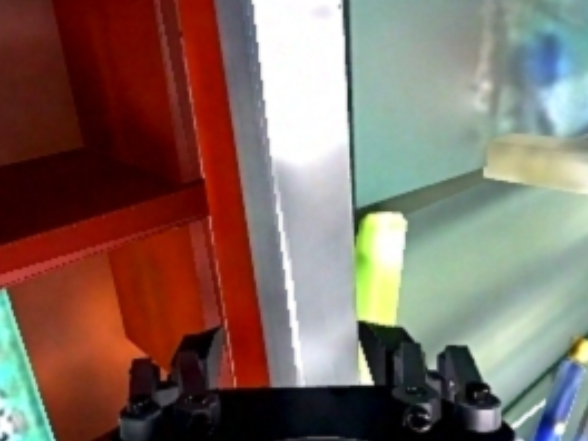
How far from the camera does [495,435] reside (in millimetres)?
116

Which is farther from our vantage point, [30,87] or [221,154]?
[30,87]

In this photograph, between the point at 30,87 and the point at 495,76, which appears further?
the point at 495,76

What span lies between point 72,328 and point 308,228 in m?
0.204

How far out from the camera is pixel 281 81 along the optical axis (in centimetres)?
14.9

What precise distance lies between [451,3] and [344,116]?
0.402m

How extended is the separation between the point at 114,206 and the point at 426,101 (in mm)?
395

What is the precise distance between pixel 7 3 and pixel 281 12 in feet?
0.579

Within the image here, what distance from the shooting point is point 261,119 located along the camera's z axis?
15.0 cm

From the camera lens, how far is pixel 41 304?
0.287 metres

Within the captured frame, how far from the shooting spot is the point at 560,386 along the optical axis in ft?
3.227

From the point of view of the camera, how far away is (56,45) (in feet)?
0.871

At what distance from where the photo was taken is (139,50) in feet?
0.673

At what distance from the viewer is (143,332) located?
11.75 inches

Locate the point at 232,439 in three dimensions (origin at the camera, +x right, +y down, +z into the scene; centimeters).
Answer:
(-1.4, 4.9, 11.3)

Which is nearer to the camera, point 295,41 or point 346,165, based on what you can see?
point 295,41

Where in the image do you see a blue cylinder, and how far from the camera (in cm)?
(566, 399), 97.5 cm

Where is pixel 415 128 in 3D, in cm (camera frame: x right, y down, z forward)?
(11.5, -8.8, 51.4)
